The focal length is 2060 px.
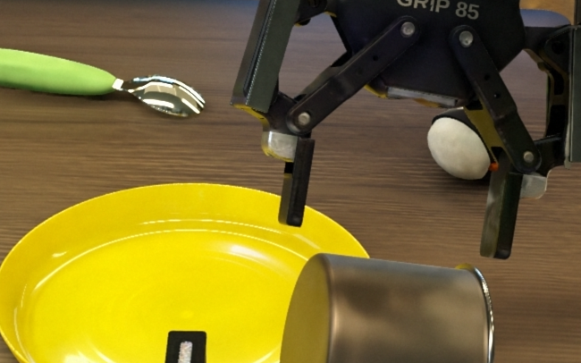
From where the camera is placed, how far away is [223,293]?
1.001 m

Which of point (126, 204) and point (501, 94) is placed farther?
point (126, 204)

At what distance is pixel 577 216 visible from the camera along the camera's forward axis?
107.2 cm

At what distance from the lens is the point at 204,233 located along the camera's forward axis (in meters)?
1.049

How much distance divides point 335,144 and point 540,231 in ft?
0.436

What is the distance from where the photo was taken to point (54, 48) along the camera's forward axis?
121.8 centimetres

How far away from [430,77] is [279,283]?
0.182 meters

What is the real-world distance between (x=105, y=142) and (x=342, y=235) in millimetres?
174

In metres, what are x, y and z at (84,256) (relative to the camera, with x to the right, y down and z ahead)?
(-0.103, 0.037, 1.031)

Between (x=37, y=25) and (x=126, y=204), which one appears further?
(x=37, y=25)

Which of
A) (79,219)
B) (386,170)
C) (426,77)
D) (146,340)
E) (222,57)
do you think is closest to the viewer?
(426,77)

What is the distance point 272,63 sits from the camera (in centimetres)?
84.6

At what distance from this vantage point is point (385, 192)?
1090 millimetres

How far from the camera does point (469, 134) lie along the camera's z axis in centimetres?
108.1

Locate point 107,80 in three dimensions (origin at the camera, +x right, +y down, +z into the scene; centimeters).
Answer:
(-10.3, -5.7, 116.1)

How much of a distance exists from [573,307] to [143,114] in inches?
11.17

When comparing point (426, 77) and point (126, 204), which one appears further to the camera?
point (126, 204)

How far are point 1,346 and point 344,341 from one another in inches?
8.41

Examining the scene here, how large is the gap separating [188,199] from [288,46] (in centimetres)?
19.7

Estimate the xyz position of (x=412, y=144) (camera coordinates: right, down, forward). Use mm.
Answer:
(67, -20, 1131)

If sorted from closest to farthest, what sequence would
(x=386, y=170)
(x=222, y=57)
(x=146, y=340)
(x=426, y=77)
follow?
(x=426, y=77) < (x=146, y=340) < (x=386, y=170) < (x=222, y=57)

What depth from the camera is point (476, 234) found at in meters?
1.057

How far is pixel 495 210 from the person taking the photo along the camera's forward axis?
885 mm
